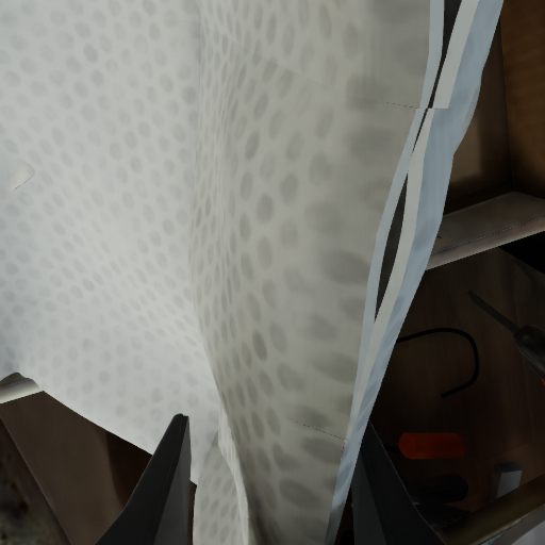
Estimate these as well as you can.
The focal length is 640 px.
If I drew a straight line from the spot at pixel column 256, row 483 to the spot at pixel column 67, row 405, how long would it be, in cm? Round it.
12 cm
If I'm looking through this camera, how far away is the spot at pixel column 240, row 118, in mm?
97 mm
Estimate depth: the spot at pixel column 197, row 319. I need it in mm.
133 mm
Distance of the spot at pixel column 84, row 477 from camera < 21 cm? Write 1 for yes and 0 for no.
0
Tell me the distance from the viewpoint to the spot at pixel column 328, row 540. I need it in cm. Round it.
10 cm
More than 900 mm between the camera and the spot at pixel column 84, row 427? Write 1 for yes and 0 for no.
0
